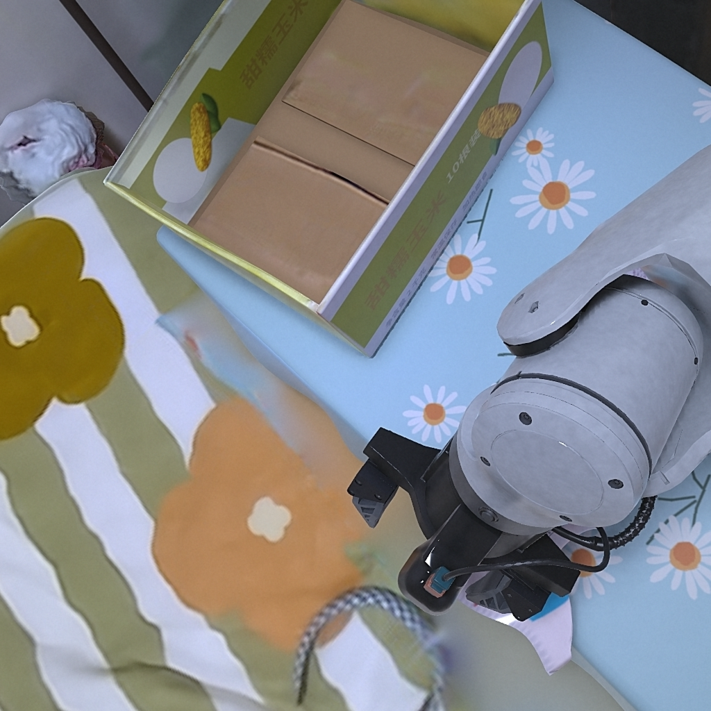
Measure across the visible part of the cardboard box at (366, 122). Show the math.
Actual size ≈ 28.0 cm
Edges: (211, 19), (477, 196)
Apparent size = √((477 − 211)² + (196 − 19)²) = 320 px
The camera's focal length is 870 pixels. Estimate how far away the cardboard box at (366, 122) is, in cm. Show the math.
Distance = focal length × actual size ÷ apparent size = 870 × 28.0 ÷ 320 = 76.1 cm
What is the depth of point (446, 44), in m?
0.818
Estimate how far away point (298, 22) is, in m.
0.836
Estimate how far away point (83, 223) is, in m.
1.111
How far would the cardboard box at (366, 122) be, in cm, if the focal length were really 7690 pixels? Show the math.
Distance = focal length × actual size ÷ apparent size = 7690 × 28.0 ÷ 320 = 672.9 cm
